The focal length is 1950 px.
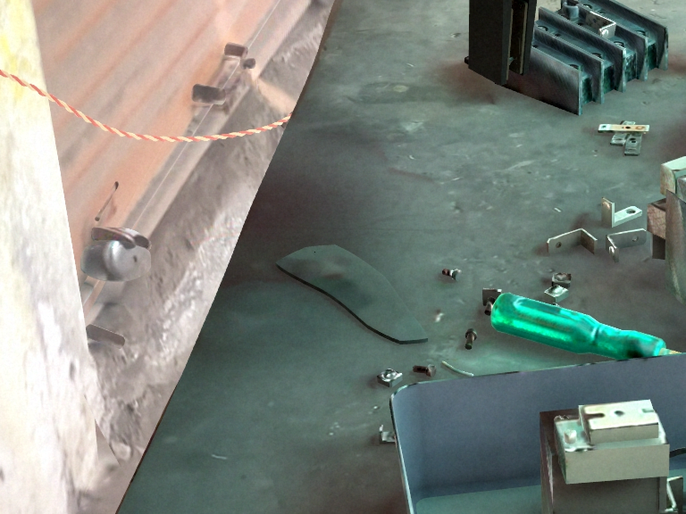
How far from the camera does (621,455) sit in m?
0.76

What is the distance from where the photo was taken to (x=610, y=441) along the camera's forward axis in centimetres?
76.6

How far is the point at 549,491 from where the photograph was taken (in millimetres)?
799

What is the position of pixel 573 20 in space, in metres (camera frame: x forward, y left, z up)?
(1.224, -0.145, 0.148)

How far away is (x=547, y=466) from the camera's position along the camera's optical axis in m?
0.80

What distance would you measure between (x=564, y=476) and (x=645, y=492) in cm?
4.2

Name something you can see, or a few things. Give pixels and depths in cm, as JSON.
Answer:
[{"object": "green screwdriver", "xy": [516, 316], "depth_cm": 95.2}]

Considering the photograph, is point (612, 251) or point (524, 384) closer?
point (524, 384)

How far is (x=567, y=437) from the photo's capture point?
0.77 metres

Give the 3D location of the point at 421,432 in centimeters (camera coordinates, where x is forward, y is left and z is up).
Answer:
(84.8, -3.4, -7.6)

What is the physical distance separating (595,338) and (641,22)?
341 mm

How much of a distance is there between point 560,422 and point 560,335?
166mm

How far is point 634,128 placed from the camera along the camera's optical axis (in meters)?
1.15

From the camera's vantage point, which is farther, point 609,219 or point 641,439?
point 609,219

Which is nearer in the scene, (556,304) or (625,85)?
(556,304)

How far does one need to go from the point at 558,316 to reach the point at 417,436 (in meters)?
0.13

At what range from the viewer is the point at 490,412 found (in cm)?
84.7

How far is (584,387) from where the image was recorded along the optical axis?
845 mm
